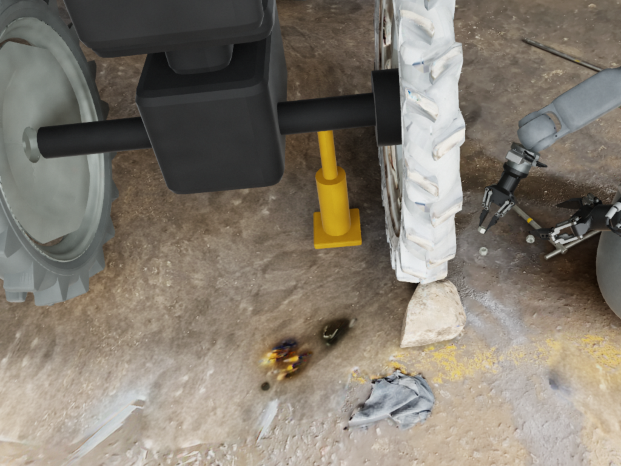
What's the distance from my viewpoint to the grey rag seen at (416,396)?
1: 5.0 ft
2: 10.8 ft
1: 5.0 ft
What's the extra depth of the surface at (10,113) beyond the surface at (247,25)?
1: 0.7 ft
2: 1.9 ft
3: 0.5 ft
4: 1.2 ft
4: 1.2 ft
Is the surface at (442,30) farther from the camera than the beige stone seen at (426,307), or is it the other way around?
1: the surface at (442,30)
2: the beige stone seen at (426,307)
2: the beige stone seen at (426,307)
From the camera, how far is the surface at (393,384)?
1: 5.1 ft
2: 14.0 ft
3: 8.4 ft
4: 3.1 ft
1: 5.1 ft
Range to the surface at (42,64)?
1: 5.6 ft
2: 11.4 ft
1: 5.6 ft
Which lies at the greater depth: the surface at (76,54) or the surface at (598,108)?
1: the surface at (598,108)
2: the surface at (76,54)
2: the surface at (76,54)
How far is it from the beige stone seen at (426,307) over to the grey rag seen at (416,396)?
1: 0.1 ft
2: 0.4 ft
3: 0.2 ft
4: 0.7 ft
4: 0.7 ft
